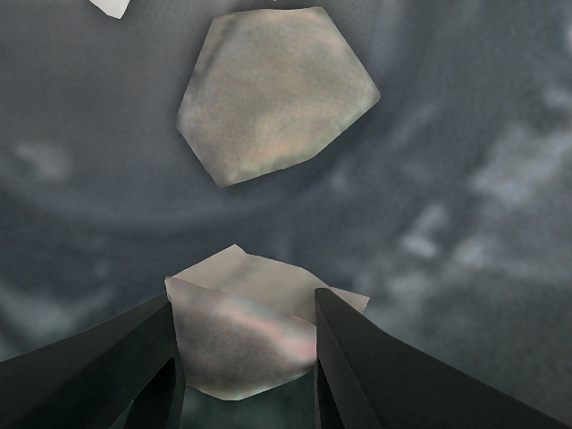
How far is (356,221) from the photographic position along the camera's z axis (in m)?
0.15

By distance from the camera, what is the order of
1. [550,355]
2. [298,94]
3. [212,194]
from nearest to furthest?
[550,355] → [298,94] → [212,194]

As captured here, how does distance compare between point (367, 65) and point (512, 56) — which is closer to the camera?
point (512, 56)

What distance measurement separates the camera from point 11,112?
5.03 inches

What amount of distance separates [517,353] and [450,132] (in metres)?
0.06

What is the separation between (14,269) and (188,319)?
69mm

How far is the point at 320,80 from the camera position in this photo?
127 mm

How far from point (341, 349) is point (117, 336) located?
0.095ft

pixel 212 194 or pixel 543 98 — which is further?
pixel 212 194

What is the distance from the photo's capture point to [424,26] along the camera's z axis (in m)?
0.14

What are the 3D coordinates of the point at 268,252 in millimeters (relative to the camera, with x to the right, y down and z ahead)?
(-5, 11, 153)

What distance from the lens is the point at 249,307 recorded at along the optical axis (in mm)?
90

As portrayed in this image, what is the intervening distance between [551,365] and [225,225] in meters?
0.09

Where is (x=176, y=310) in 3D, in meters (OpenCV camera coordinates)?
(-0.019, 0.016, 0.088)

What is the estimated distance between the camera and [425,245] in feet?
0.44

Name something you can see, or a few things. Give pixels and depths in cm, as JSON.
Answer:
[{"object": "off-white angular chunk", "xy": [284, 91], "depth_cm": 12.8}]

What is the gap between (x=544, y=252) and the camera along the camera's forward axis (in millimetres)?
113

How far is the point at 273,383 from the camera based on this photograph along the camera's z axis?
0.333ft
